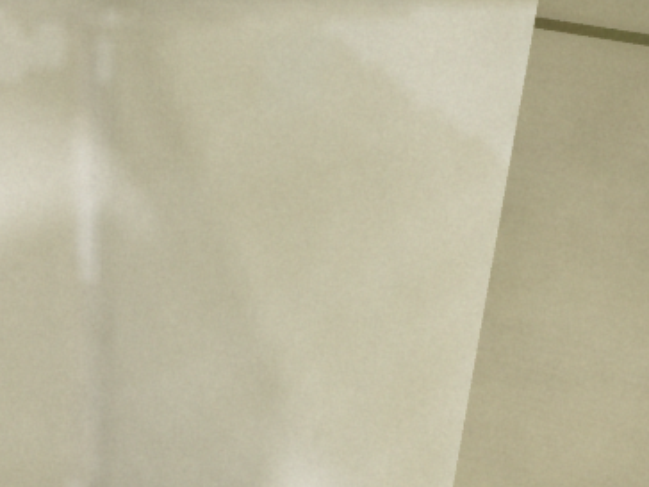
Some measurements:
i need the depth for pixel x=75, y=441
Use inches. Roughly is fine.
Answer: 3 in.
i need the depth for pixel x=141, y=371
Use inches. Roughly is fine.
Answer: 3 in.
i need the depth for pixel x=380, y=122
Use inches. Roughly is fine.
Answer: 4 in.
